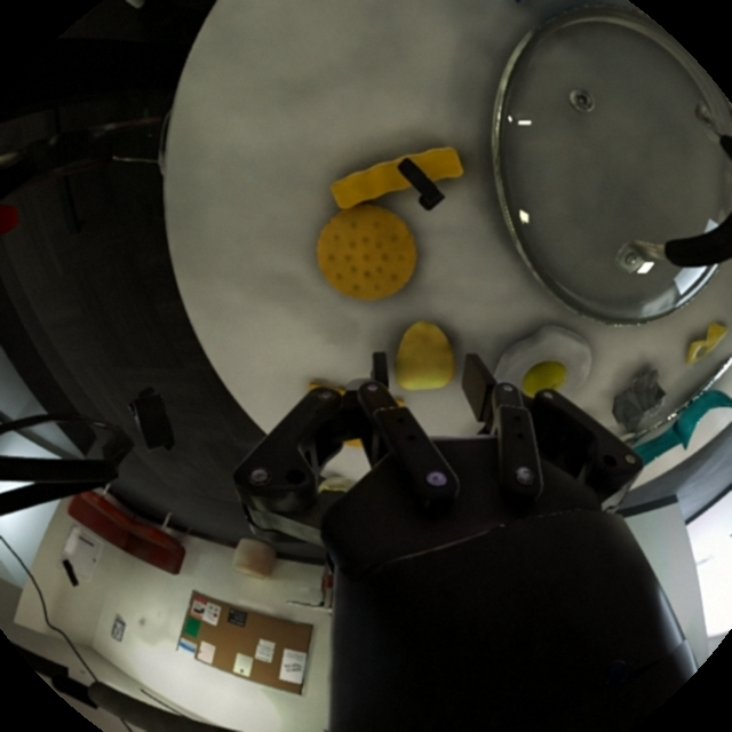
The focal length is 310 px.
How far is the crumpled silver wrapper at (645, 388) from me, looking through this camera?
about 16.0cm
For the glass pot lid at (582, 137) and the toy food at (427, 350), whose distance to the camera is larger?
the toy food
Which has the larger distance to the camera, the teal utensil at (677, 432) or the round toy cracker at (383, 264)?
the teal utensil
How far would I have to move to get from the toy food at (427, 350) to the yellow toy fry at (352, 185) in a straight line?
about 9.3cm
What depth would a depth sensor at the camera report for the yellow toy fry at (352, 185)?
about 11.0cm
